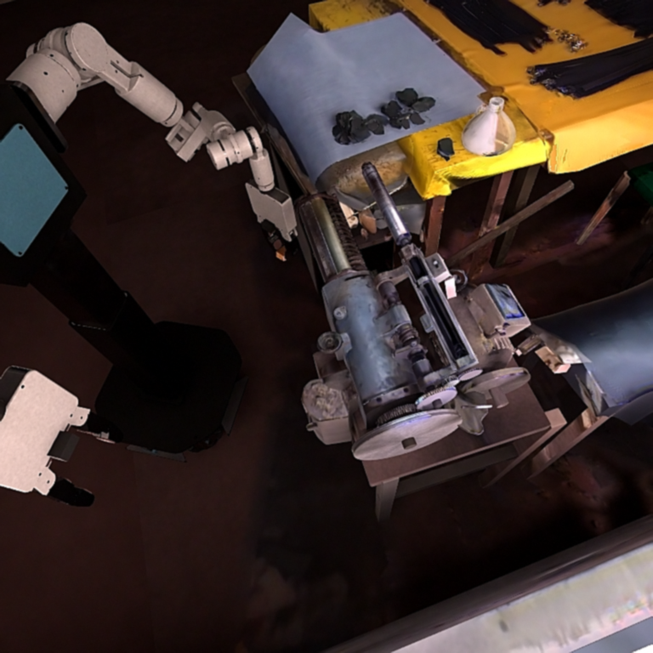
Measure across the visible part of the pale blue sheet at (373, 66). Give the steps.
Physical size ≈ 68.8 cm
Edge pixels: (272, 112), (432, 41)
Apparent size = √((432 − 272)² + (112 − 41)²) = 175 px
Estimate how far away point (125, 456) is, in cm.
190.8
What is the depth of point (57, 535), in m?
1.770
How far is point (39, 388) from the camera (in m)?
0.674
